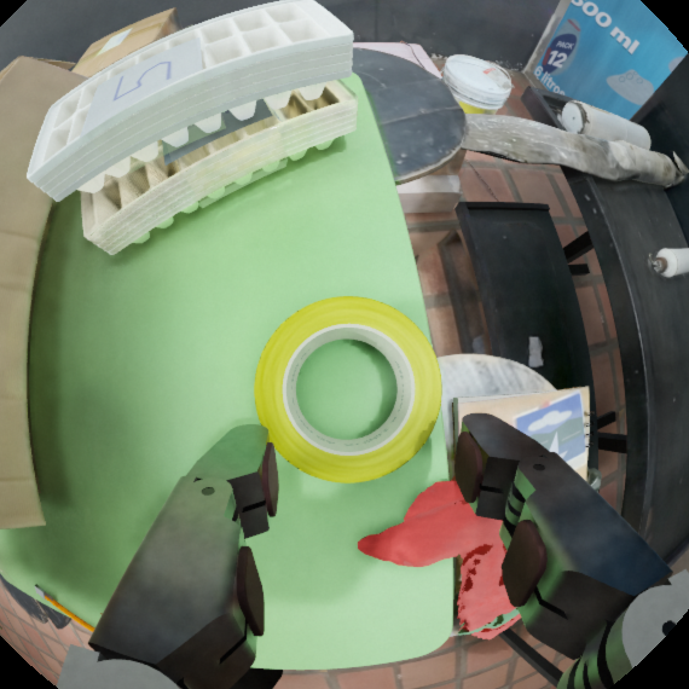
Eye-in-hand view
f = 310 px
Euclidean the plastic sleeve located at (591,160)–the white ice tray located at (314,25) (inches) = 16.6
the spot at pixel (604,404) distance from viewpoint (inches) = 36.0
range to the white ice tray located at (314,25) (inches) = 5.2
